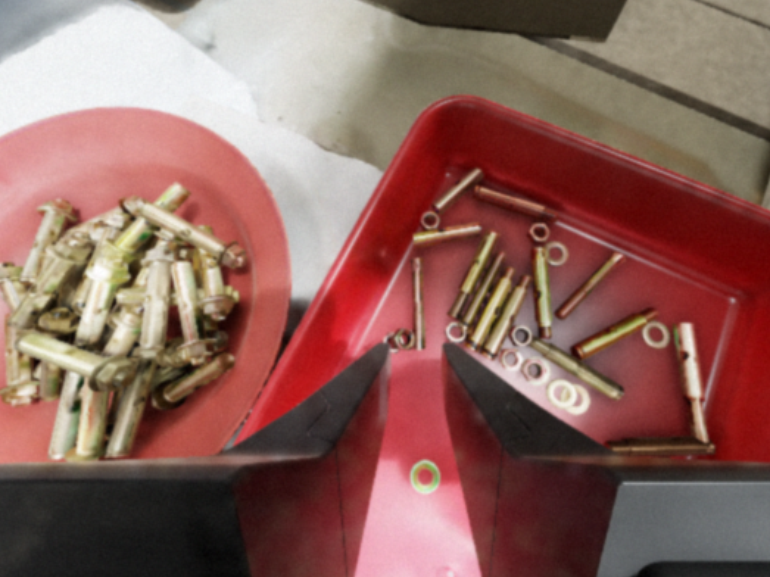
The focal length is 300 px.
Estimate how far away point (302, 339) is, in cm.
14.2
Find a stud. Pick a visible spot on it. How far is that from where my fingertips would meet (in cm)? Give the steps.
Where the fingertips would meet: pixel (416, 360), depth ≈ 10.0 cm
Stud: pixel (417, 292), depth ≈ 18.0 cm
Forward = object depth − fingertip depth = 18.0 − 10.0 = 8.0 cm
Right of the fingertips ≈ 0.1 cm
Down from the fingertips ≈ -1.8 cm
Distance = √(forward² + right² + down²) = √(8.0² + 0.1² + (-1.8)²) = 8.2 cm
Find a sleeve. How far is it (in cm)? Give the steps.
Pixel: (438, 203)
Edge pixels: (434, 211), (479, 170)
Size in pixels = √((479 − 434)² + (211 − 170)²) = 61 px
Real size ≈ 3.8 cm
Depth = focal length × real size ÷ size in pixels = 300 × 3.8 ÷ 61 = 18.7 cm
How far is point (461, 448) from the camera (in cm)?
7.1
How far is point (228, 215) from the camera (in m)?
0.186
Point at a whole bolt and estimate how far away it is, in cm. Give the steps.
Pixel: (112, 376)
Edge pixels: (15, 348), (133, 380)
Size in pixels = √((133 − 15)² + (380 − 348)²) = 122 px
Real size ≈ 5.5 cm
Depth = focal length × real size ÷ size in pixels = 300 × 5.5 ÷ 122 = 13.5 cm
